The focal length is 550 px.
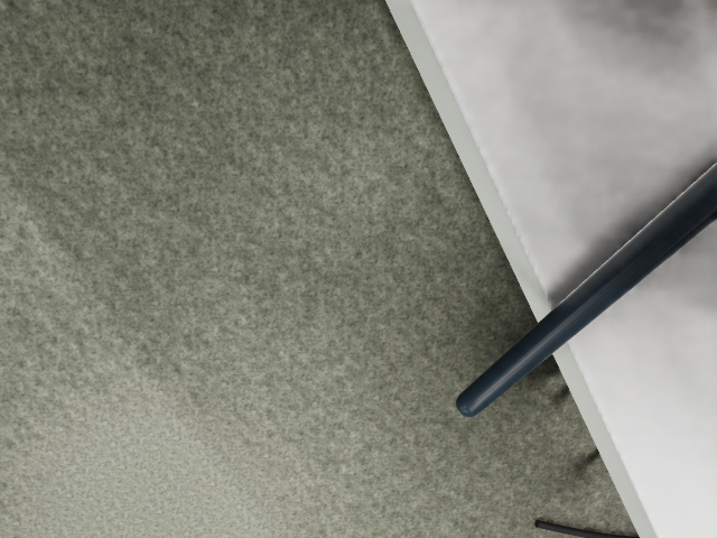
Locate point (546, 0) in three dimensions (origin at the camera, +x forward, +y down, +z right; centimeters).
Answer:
(8.4, -4.1, 2.9)

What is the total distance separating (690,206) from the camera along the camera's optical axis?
0.088 metres

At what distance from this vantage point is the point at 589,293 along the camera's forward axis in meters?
0.091

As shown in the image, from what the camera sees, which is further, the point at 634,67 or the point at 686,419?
the point at 686,419

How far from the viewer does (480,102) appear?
87 mm

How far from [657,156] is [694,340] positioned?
0.037 meters

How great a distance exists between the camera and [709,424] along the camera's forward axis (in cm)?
10.9

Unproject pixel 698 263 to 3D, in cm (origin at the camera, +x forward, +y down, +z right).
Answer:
(9.9, -0.1, 6.1)

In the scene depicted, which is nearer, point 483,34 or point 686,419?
point 483,34

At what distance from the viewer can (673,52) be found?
8.7 cm

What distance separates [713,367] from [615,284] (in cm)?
3.4

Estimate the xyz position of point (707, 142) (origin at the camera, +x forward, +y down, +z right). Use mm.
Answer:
(92, -21, 59)

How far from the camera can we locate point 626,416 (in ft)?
0.351

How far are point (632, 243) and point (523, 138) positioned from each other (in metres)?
0.025

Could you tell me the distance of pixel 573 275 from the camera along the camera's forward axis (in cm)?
9.7

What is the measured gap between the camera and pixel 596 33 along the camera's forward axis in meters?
0.086

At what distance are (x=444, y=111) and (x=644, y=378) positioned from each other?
0.209 feet

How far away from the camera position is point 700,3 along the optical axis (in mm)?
86

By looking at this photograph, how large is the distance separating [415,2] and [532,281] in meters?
0.053
